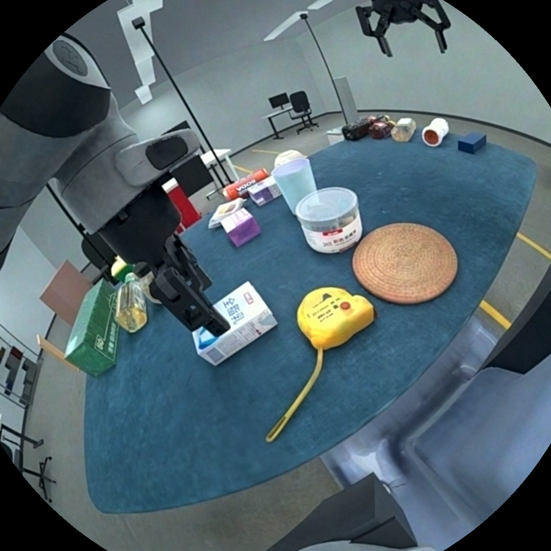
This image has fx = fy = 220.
depth to pixel 274,181 = 22 in
depth to the clear round tub near 343,237 = 13 in
depth to the tape measure near 327,316 = 9 in
depth to the white bottle near 436,132 = 17 in
depth to the woven mat near 390,274 = 10 in
